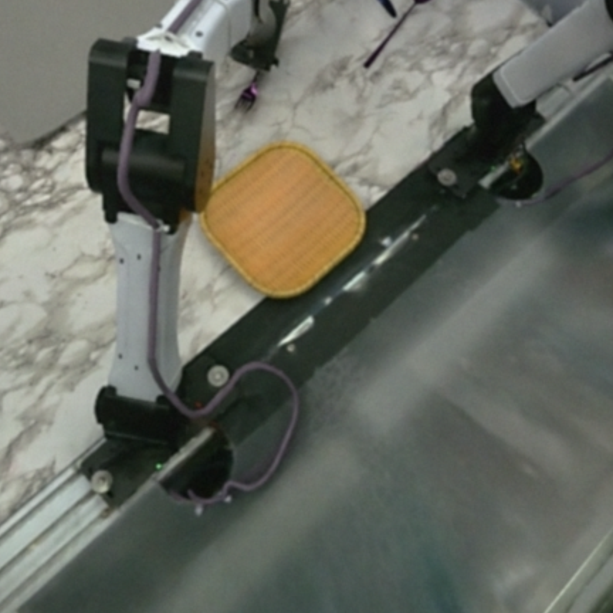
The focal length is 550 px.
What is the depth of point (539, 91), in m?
0.647
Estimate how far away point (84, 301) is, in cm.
73.7
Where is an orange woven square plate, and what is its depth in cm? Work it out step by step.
Position in the image: (277, 193)
Edge pixels: (229, 263), (334, 171)
Size in the image = √((334 − 229)² + (263 − 171)²) = 140 px
Actual size ≈ 19.9 cm
Distance from the camera = focal length × actual size / size in the image = 550 × 19.9 / 140 = 78.2 cm
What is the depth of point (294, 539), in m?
0.679
